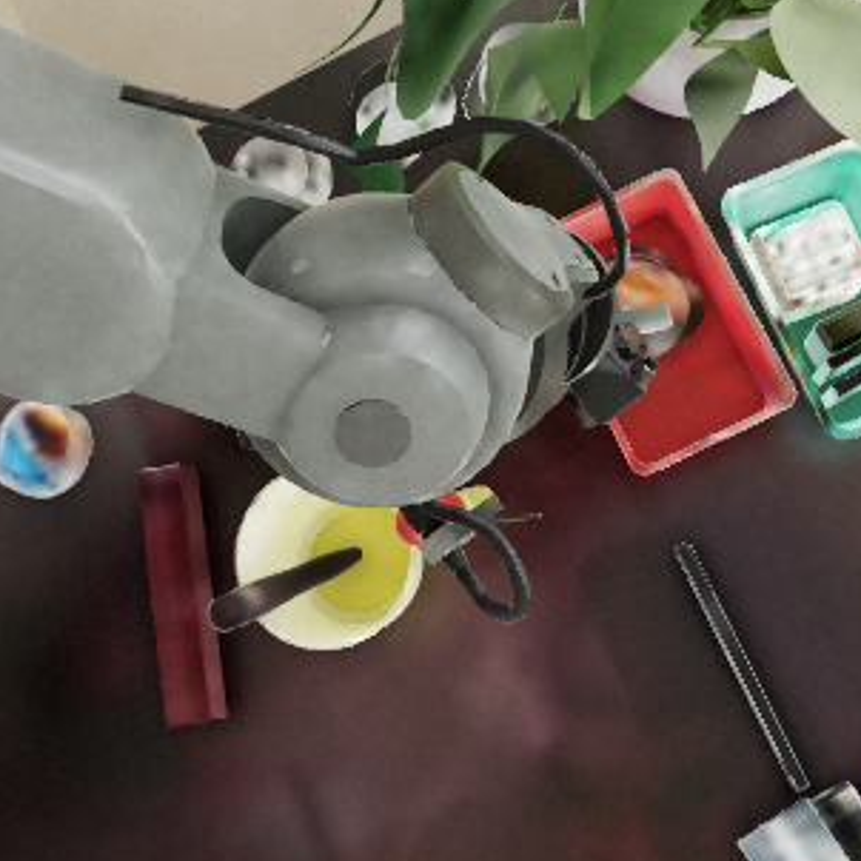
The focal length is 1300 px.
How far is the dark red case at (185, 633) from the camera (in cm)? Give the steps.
Real size ~ 14.5 cm
Opposite edges: (165, 467), (197, 723)
Size in the image = sqrt((197 - 165)**2 + (723 - 467)**2) = 258 px
Depth = focal length * real size / size in the image = 1300 * 14.5 / 258 = 73.1 cm
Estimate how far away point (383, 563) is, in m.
0.75
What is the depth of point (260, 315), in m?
0.35
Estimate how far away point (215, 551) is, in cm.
77.1
